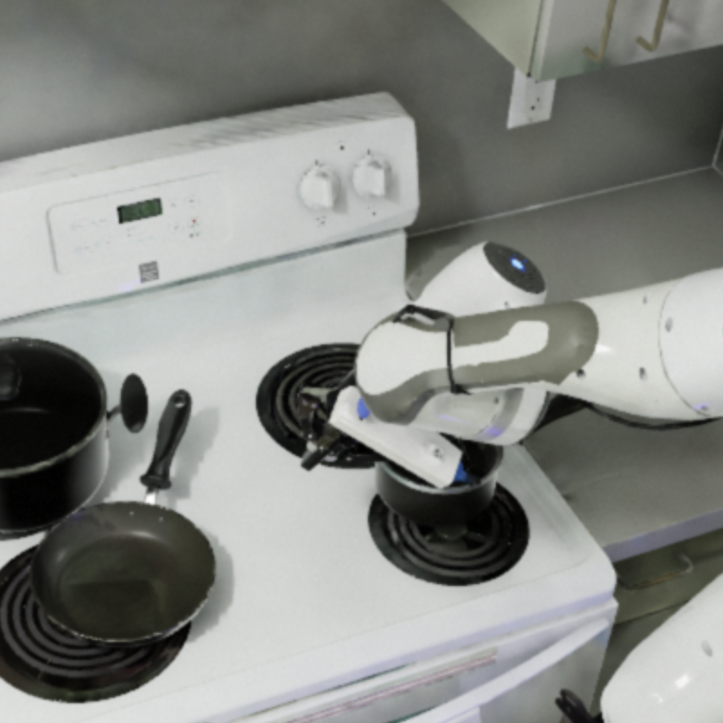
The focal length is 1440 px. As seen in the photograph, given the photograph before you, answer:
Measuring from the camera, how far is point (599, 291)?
6.762 ft

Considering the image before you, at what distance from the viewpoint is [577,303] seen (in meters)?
1.134

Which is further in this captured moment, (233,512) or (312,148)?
(312,148)

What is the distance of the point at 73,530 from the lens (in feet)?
5.281

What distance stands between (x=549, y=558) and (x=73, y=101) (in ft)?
2.569

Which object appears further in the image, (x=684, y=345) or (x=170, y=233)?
(x=170, y=233)

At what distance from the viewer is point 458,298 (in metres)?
1.325

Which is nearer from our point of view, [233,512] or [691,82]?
[233,512]

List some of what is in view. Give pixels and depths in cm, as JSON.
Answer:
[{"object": "black pot", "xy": [15, 498], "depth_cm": 157.8}, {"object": "black frying pan", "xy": [139, 556], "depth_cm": 161.3}]

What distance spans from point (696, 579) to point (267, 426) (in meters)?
0.591

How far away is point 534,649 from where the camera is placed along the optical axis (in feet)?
5.428

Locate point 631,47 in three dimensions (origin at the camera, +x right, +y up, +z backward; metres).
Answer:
(0.300, 0.349, -1.644)

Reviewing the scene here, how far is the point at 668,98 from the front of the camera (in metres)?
2.185

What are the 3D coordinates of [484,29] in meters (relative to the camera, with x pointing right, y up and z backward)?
(0.140, 0.380, -1.685)

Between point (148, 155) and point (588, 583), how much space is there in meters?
0.725

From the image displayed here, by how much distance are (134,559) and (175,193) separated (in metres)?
0.458

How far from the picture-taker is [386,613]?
1596mm

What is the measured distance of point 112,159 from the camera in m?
1.737
